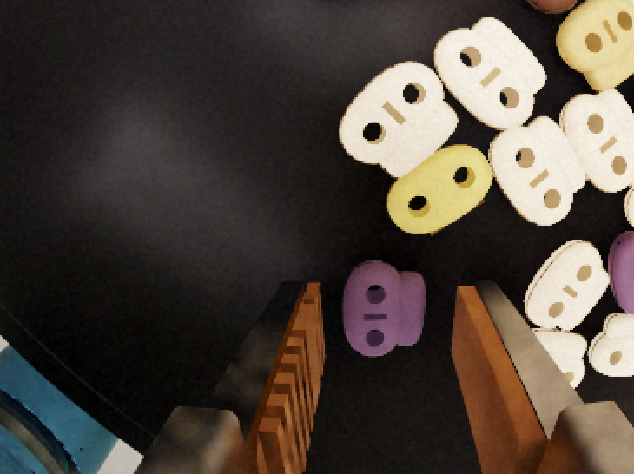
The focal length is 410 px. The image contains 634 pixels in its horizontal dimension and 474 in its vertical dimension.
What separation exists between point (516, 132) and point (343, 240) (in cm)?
3.8

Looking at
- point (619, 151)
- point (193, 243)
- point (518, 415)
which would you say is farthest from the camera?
point (193, 243)

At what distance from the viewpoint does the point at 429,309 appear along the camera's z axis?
8.0 centimetres

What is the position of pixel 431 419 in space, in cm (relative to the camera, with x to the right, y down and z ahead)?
(2.7, 4.4, 8.9)

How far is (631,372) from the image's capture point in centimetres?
7.2

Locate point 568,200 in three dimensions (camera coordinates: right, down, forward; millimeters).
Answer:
(45, -8, 64)

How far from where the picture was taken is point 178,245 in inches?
3.26

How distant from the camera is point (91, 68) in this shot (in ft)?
0.24

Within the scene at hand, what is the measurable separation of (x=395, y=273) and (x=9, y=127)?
9.7 cm

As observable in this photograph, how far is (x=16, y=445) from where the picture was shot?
24.2cm

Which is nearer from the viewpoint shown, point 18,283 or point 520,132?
point 520,132

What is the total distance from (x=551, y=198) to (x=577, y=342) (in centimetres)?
3.3

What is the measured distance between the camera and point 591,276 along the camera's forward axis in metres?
0.07

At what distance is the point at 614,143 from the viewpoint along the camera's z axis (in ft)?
0.19

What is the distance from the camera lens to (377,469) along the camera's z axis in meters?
0.10

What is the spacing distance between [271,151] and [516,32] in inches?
1.98

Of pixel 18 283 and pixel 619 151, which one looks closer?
pixel 619 151

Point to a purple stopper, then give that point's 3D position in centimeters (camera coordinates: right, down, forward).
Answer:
(393,320), at (1.4, 1.6, 7.5)
